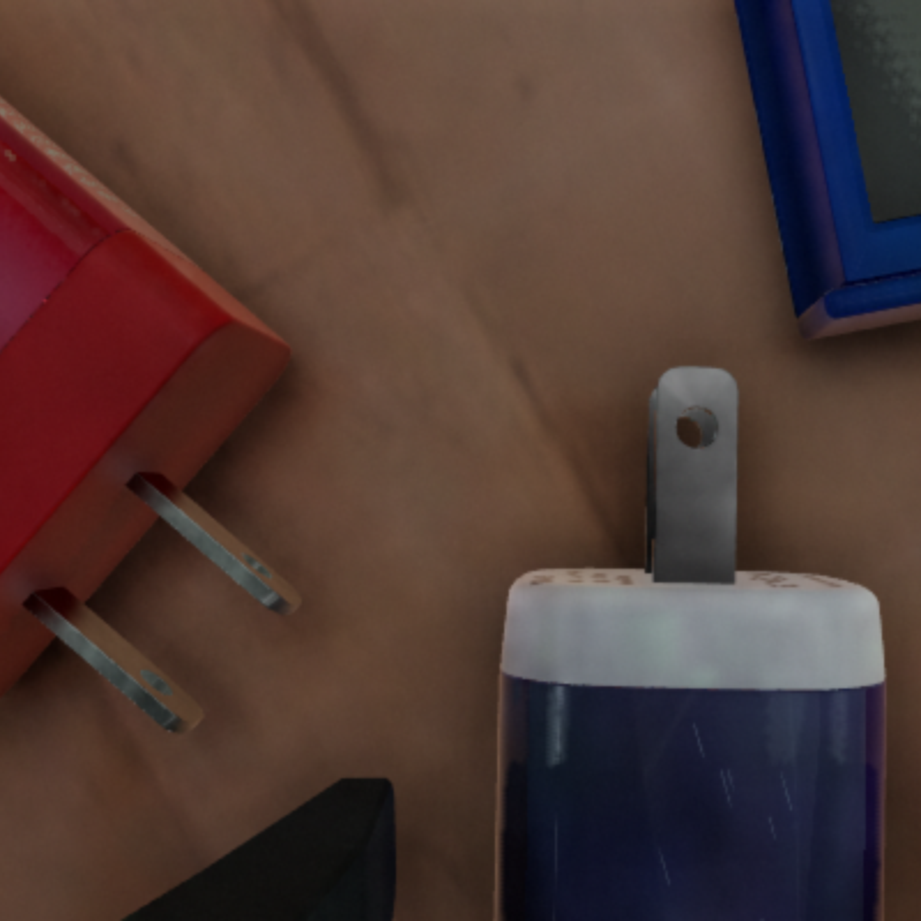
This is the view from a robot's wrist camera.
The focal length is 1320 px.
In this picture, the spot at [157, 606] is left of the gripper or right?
That's left.
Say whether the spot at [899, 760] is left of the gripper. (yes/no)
No
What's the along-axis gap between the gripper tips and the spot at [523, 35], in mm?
About 35 millimeters, forward only.
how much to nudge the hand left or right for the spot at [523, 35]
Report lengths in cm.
That's 1.5 centimeters left.
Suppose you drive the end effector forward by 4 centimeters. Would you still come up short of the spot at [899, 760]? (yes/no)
No
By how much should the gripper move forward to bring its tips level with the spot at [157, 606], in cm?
Looks like 2.1 centimeters.
